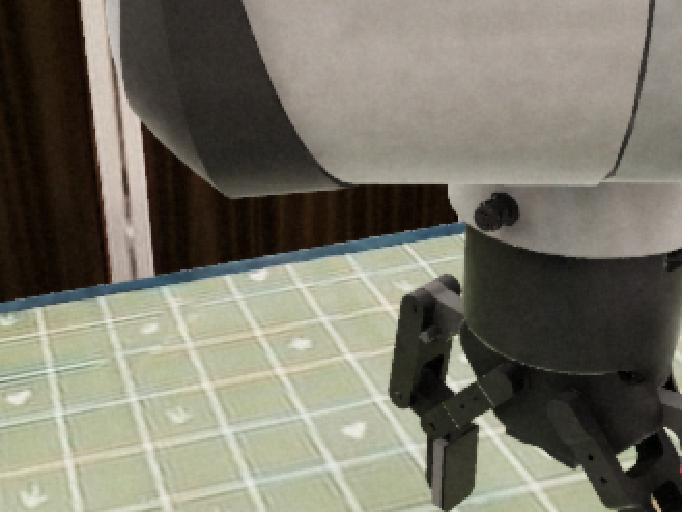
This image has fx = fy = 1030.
| depth of the point at (81, 175) | 108.1 cm. |
| dist the point at (309, 9) to the point at (52, 218) | 94.4 cm. |
| the point at (197, 359) camera depth | 67.4 cm. |
| estimated depth of the point at (309, 9) | 20.1 cm. |
| sensor-to-point at (152, 7) distance | 20.2 cm. |
| range to the point at (546, 34) | 20.1 cm. |
